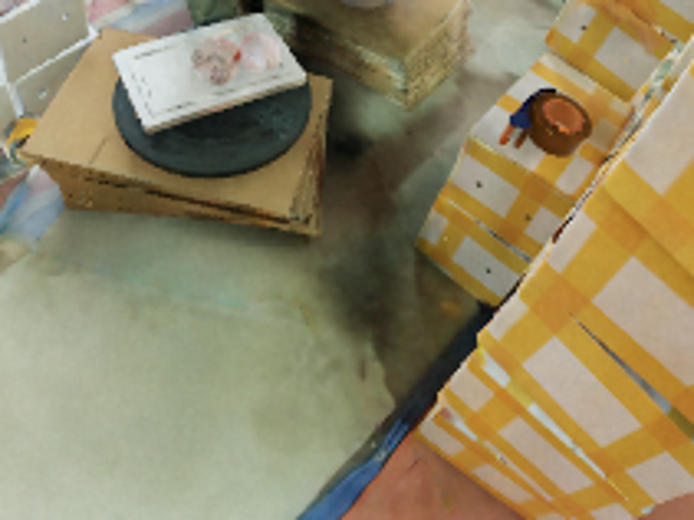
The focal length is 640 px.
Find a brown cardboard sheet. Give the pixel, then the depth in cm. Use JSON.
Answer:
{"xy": [83, 143], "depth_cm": 109.6}

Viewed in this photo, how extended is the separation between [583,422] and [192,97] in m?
0.861

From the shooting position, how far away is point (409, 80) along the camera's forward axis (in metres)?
1.453

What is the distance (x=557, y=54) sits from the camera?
1.192 m

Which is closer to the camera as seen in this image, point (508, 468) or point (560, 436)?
point (560, 436)

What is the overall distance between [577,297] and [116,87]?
932mm

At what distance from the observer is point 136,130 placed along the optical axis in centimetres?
110.0

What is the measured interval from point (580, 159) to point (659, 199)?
1.927 feet

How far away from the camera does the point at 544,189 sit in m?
0.994

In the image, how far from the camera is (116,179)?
109.9cm

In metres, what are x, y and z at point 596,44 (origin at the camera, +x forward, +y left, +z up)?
(1.104, -0.474, 0.416)

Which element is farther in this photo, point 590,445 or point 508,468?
point 508,468

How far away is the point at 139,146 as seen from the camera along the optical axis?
108.3 cm

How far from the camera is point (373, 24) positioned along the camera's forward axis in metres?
1.446

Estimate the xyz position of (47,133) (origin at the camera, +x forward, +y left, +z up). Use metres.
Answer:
(1.093, 0.568, 0.230)

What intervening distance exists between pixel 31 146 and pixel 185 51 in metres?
0.356

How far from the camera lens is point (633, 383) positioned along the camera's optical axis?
0.637 m
